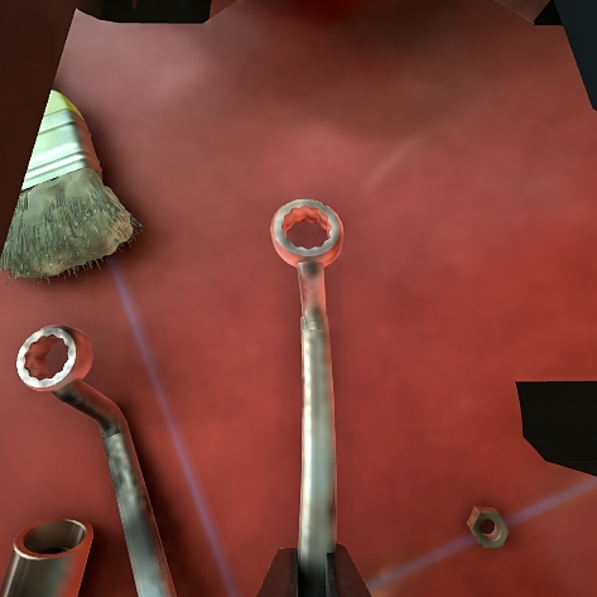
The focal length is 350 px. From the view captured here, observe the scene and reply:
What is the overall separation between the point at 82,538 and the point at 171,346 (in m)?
0.067

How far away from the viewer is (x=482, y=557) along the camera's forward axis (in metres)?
0.114

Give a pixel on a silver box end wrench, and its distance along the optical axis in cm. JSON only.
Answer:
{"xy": [314, 366], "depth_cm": 9.3}

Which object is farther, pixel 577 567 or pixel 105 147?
pixel 105 147

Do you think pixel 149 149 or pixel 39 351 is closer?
pixel 39 351

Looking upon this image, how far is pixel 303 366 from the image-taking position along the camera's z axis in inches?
3.71

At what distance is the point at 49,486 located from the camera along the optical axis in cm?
12.2

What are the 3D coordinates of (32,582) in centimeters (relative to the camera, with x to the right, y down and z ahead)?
(-7.5, 7.9, 9.9)

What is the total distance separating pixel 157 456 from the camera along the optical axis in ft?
0.399

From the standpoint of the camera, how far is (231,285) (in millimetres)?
128

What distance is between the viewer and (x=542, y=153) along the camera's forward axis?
0.425 feet

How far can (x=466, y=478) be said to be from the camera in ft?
0.384

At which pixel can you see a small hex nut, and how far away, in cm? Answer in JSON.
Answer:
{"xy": [499, 538], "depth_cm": 11.1}

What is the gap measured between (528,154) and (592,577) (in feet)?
0.475

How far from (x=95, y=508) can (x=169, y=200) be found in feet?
0.367

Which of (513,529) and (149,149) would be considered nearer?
(513,529)

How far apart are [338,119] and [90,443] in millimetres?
150

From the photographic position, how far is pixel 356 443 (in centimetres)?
12.0

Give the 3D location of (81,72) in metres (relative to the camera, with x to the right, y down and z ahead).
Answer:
(-0.089, -0.093, 0.141)
